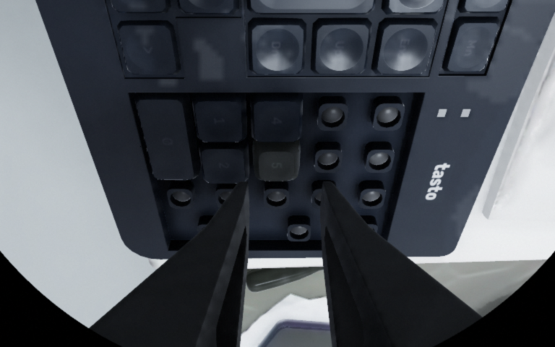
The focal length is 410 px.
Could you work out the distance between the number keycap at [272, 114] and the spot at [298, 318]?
Just about 40.8 cm.
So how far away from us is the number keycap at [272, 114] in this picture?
I'd estimate 13.6 cm.
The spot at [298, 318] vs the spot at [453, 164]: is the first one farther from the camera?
Yes.
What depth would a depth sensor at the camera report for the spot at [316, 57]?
The depth is 12.4 cm.
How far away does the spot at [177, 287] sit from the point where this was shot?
It's roughly 7.8 cm from the lens.
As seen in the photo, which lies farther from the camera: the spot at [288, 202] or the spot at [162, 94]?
The spot at [288, 202] is farther.
